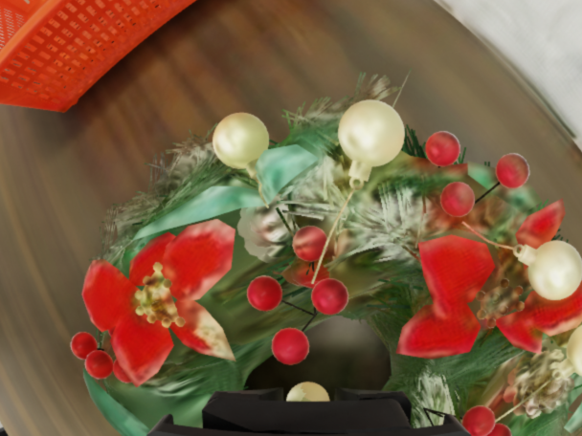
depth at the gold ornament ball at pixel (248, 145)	14.1 centimetres
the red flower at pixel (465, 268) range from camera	12.6 centimetres
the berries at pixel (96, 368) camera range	13.7 centimetres
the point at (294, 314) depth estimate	18.1 centimetres
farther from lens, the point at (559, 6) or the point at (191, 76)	The point at (191, 76)
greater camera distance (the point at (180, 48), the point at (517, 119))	The point at (180, 48)
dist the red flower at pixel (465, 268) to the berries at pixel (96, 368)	16.4 centimetres
